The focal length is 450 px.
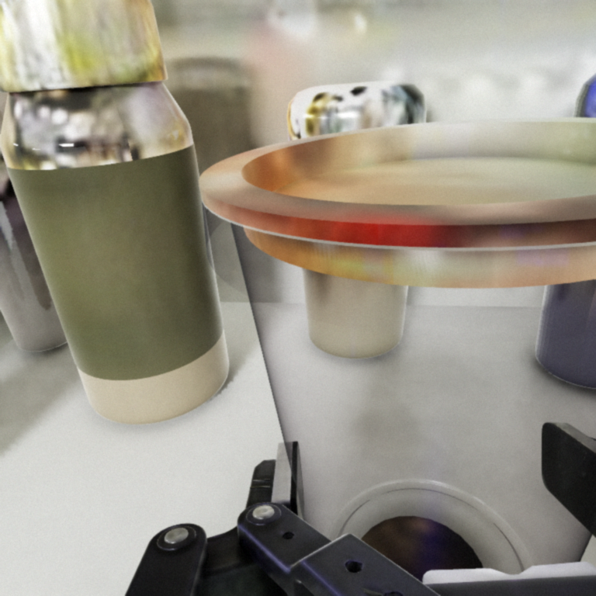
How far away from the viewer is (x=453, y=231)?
0.049m

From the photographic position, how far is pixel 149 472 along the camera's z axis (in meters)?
0.197

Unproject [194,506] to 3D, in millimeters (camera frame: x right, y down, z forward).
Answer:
(-41, 83, 180)

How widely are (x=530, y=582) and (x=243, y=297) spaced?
27.2cm

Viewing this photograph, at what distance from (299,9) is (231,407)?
215 mm

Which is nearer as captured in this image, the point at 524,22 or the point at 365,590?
the point at 365,590

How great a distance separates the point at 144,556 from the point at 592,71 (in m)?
0.291

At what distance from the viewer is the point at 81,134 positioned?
161 mm

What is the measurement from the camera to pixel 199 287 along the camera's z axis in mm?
210

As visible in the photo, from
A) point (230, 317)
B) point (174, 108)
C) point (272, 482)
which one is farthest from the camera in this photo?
point (230, 317)

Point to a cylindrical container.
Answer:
[98, 194]

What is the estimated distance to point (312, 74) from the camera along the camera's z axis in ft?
0.845

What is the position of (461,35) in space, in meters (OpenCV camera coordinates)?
(0.086, -0.139, 0.238)

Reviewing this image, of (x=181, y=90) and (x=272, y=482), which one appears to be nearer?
(x=272, y=482)

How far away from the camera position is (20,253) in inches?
10.25

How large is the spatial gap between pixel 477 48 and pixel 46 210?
226mm

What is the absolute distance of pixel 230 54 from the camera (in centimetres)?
25.9

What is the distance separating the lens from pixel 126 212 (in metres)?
0.175
